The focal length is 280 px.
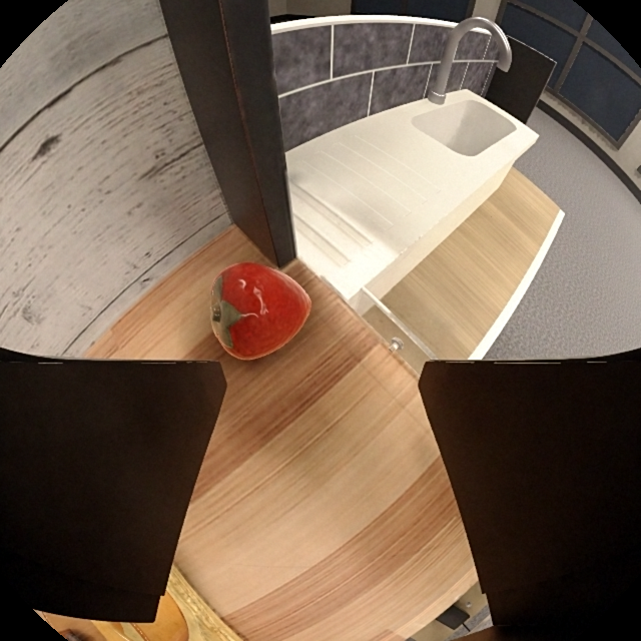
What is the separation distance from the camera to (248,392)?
0.13m

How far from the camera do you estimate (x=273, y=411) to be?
0.405ft

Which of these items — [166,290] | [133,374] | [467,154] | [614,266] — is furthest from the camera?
[614,266]

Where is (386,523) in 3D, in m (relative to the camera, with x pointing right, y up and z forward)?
(0.030, -0.094, 0.104)

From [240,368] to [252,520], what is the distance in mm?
74

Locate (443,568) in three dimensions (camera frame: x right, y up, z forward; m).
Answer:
(0.062, -0.125, 0.092)

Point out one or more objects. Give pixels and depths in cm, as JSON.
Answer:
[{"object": "red strawberry", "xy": [250, 332], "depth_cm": 10.0}]

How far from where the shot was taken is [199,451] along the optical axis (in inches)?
2.58

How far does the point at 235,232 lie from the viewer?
15.9 cm

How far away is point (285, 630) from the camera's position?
0.08 m

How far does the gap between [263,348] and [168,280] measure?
3.36 inches

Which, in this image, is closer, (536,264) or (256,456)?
(256,456)

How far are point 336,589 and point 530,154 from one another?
201.2 cm

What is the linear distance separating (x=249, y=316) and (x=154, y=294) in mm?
86

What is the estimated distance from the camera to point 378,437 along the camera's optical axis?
11.9 centimetres

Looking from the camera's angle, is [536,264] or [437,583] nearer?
[437,583]

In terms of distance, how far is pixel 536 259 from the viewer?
29.6 cm

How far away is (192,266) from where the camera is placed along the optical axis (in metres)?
0.15
